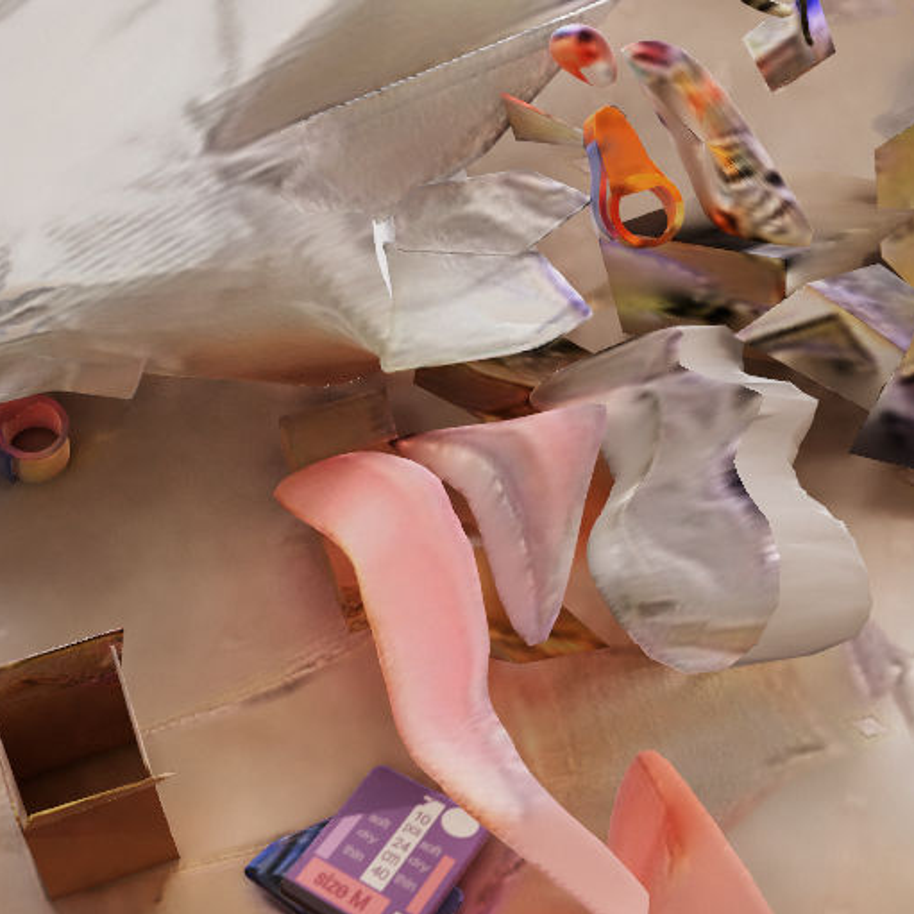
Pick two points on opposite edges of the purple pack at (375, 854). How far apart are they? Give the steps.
Actual size ≈ 15.5 cm
Edge pixels: (329, 822), (443, 901)
Size in pixels = sqrt((443 - 329)^2 + (901 - 822)^2) = 139 px
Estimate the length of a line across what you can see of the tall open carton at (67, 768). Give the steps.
Actual size ≈ 14.9 cm
Edge pixels: (7, 789), (142, 743)
Size in pixels = sqrt((142 - 7)^2 + (789 - 743)^2) = 143 px
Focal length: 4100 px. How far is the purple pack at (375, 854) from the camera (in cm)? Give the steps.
Distance from the camera = focal length * actual size / size in pixels = 4100 * 15.5 / 139 = 457.2 cm
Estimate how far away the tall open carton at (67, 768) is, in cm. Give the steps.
Distance from the camera = focal length * actual size / size in pixels = 4100 * 14.9 / 143 = 427.2 cm
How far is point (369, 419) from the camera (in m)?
4.661
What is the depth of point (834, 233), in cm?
463.8
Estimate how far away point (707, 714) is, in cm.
461.8
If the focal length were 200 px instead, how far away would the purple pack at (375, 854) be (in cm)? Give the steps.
Distance from the camera = focal length * actual size / size in pixels = 200 * 15.5 / 139 = 22.3 cm
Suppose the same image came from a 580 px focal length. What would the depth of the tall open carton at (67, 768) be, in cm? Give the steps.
Distance from the camera = focal length * actual size / size in pixels = 580 * 14.9 / 143 = 60.4 cm
